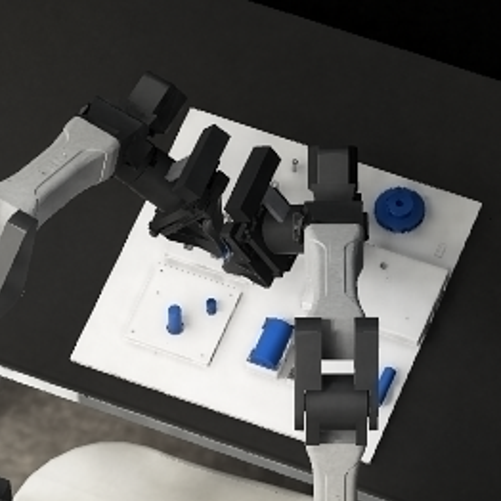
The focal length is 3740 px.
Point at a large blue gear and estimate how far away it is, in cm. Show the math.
Pixel: (389, 205)
Endpoints: (374, 209), (424, 209)
Span in pixels = 424 − 374 = 50 px
Physical span ≈ 6.0 cm
Distance from the camera = focal length × physical span ÷ span in pixels = 3740 × 6.0 ÷ 50 = 448.8 cm
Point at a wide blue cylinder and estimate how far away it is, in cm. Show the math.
Pixel: (270, 335)
Endpoints: (261, 364), (283, 321)
Span in pixels = √((283 − 261)² + (364 − 321)²) = 48 px
Physical span ≈ 6.0 cm
Distance from the camera = focal length × physical span ÷ span in pixels = 3740 × 6.0 ÷ 48 = 467.5 cm
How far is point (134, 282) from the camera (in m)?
4.532
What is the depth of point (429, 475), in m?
4.398
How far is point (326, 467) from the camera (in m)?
4.056
